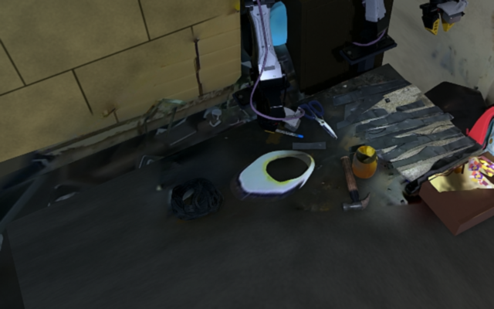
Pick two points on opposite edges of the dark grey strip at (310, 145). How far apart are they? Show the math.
Physical size ~ 11.0 cm
Edges: (292, 145), (325, 145)
Size in the image = 325 - 292 = 33 px
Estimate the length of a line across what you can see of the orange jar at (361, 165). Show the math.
Physical size ~ 7.4 cm
Edges: (352, 164), (375, 168)
Size in the image = sqrt((375 - 352)**2 + (168 - 164)**2) = 23 px
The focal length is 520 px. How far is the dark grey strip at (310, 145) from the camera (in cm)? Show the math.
Depth = focal length * physical size / size in the image = 520 * 11.0 / 33 = 173.3 cm
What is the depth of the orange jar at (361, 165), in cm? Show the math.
Depth = focal length * physical size / size in the image = 520 * 7.4 / 23 = 167.3 cm
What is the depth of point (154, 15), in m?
1.877
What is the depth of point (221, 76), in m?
2.246
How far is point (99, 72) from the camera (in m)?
1.939
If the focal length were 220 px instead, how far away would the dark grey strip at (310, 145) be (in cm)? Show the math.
Depth = focal length * physical size / size in the image = 220 * 11.0 / 33 = 73.3 cm
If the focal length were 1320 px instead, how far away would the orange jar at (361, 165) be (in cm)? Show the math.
Depth = focal length * physical size / size in the image = 1320 * 7.4 / 23 = 424.7 cm
